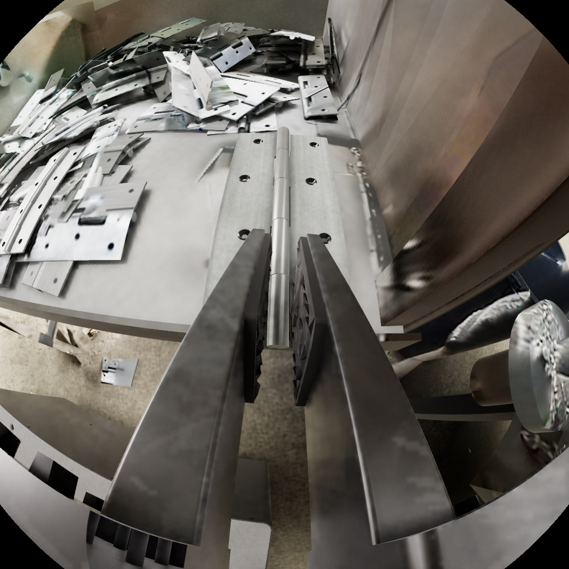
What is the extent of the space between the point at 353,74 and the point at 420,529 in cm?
33.8

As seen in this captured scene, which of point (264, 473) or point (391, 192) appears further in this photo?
point (264, 473)

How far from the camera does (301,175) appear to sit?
0.393 feet

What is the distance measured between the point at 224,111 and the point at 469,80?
211 millimetres

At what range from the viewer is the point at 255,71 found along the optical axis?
0.296 m

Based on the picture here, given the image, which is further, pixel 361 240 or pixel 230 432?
pixel 361 240

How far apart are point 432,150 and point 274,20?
61.4cm

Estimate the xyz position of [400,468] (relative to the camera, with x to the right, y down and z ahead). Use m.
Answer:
(0.011, 0.017, 0.016)

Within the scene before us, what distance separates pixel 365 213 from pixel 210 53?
1.179 ft

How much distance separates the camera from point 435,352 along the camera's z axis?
48.2 centimetres

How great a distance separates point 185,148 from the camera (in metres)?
0.193

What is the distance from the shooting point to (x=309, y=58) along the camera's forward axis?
10.21 inches

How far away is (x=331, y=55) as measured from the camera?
0.752ft

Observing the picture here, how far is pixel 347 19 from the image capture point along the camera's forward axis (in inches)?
7.69

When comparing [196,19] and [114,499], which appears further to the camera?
[196,19]

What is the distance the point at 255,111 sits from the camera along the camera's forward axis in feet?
0.671

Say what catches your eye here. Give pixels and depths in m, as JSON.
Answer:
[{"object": "steel hinge", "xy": [211, 94], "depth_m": 0.205}]

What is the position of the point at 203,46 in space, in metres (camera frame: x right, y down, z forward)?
(-0.130, -0.384, 0.252)
